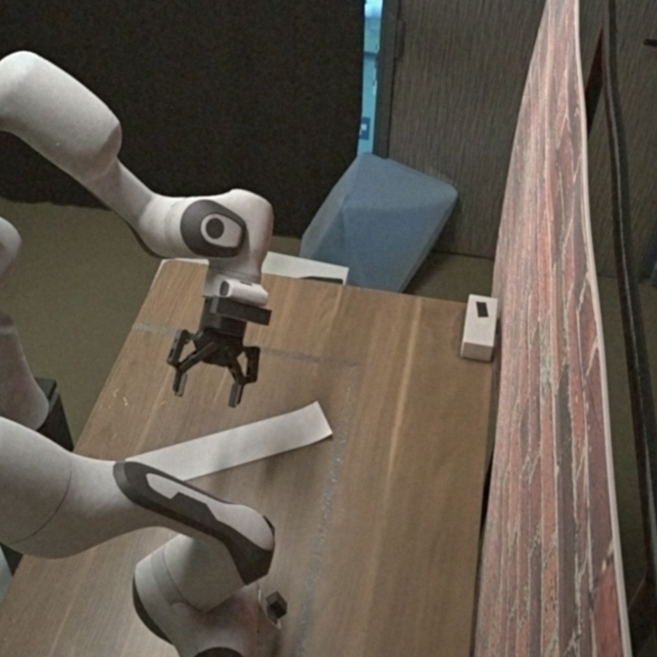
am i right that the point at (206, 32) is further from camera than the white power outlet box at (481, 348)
yes
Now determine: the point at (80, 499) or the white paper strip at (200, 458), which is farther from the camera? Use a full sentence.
Depth comparison of the point at (80, 499) and the white paper strip at (200, 458): the farther is the white paper strip at (200, 458).
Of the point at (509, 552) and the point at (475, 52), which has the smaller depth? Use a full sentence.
Between the point at (509, 552) and the point at (475, 52), the one that comes first in depth is the point at (509, 552).
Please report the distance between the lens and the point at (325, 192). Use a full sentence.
In this image, the depth of the point at (325, 192) is roughly 3.22 metres.
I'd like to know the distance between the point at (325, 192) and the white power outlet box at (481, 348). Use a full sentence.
The distance of the point at (325, 192) from the white power outlet box at (481, 348) is about 1.53 metres.
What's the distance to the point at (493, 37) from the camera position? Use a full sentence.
The scene depth at the point at (493, 37) is 2.76 metres.
